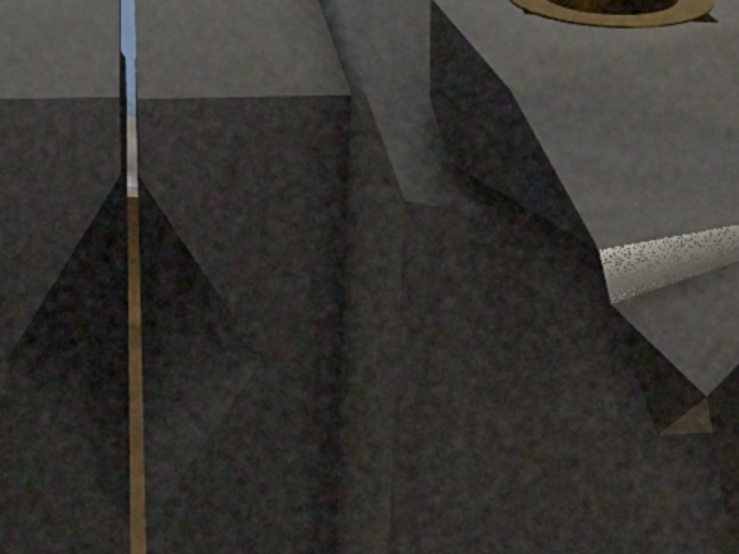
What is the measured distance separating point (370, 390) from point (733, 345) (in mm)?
22

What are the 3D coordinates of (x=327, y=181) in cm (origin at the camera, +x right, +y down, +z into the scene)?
(-0.1, -0.3, 6.1)

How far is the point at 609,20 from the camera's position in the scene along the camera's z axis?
49 millimetres

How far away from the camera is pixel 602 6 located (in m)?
0.053

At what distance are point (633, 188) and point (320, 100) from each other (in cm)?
2.1

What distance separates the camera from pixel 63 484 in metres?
0.065

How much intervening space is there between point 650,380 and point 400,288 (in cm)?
1.4

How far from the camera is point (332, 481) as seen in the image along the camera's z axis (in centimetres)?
6.7

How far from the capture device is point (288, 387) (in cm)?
6.4

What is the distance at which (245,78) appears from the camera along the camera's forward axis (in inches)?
2.38

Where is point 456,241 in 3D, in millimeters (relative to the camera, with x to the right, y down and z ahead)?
(2, -1, 48)

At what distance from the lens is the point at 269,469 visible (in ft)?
0.216

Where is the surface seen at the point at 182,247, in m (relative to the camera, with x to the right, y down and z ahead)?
(-0.009, -0.001, 0.081)

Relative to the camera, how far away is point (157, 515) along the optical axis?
6.6cm

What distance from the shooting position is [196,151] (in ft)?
0.195

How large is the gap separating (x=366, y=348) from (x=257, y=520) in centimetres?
1.3
